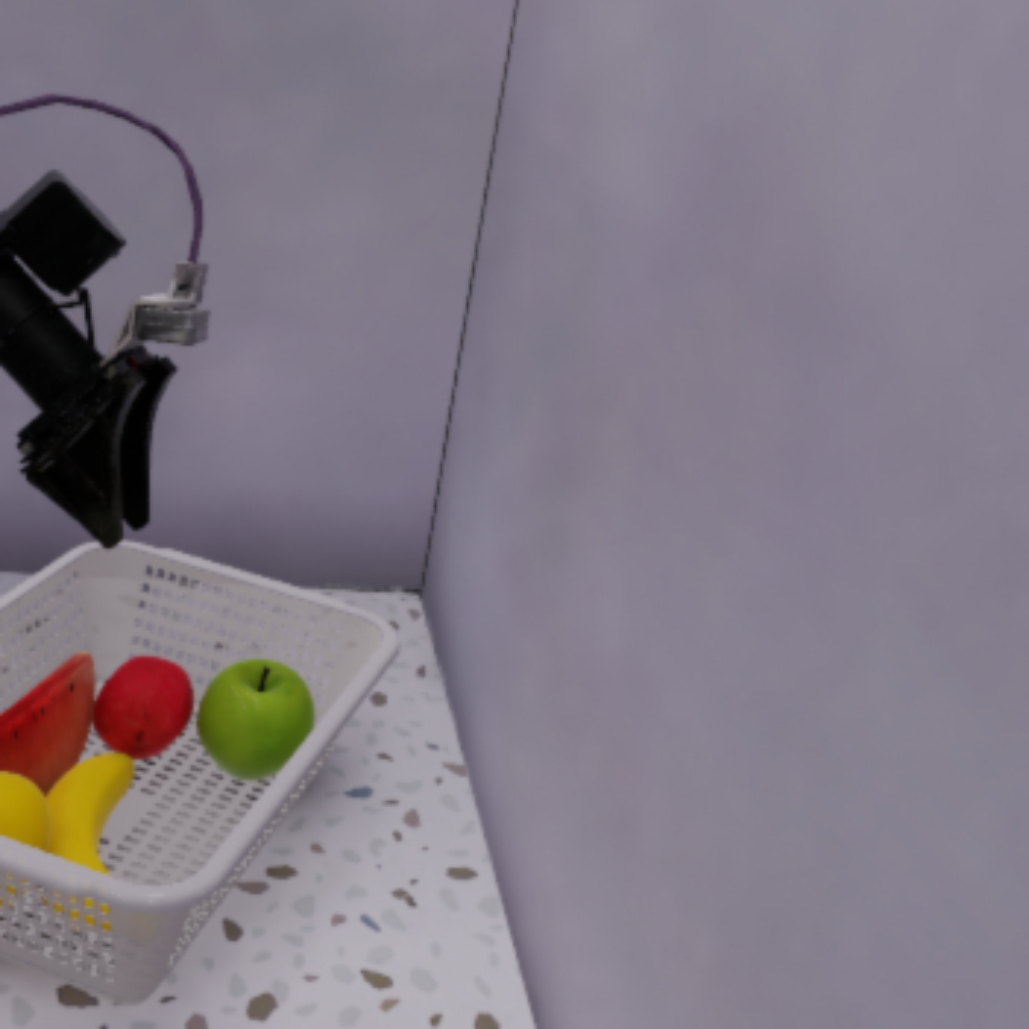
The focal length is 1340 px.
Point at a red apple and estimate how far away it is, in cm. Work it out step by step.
Location: (124, 719)
Edges: (108, 744), (184, 668)
Span in pixels = sqrt((184 - 108)^2 + (744 - 668)^2) = 107 px
True span ≈ 7.0 cm
Distance from the camera = focal length * true span / span in pixels = 1340 * 7.0 / 107 = 87.7 cm
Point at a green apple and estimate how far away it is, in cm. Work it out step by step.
Location: (253, 696)
Edges: (212, 758), (297, 674)
Span in pixels = sqrt((297 - 212)^2 + (758 - 674)^2) = 120 px
True span ≈ 7.9 cm
Distance from the camera = focal length * true span / span in pixels = 1340 * 7.9 / 120 = 88.2 cm
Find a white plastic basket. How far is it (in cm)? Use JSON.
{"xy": [150, 942], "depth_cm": 71.0}
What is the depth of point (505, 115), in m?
1.18
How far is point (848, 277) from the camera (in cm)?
50.8
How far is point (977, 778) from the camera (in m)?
0.40
